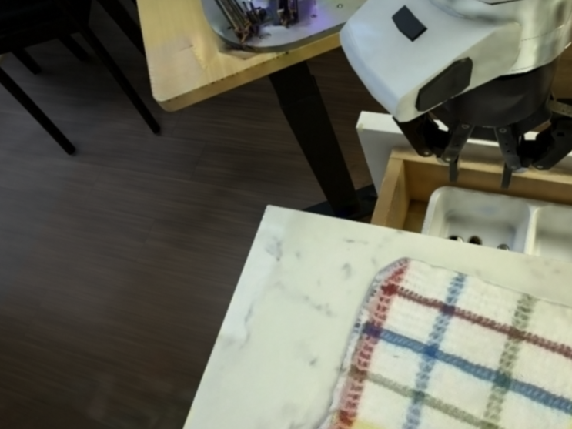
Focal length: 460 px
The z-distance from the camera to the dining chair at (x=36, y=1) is 4.7 ft.
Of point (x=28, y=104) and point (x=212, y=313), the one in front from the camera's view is point (x=212, y=313).
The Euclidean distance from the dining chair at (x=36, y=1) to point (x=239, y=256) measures 3.0 ft.
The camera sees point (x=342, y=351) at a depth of 1.0 ft.
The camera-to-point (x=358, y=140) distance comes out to 4.8 ft.
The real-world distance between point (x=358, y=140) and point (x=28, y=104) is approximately 3.6 ft.
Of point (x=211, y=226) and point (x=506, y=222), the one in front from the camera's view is point (x=506, y=222).
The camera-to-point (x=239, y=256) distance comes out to 4.7 ft.
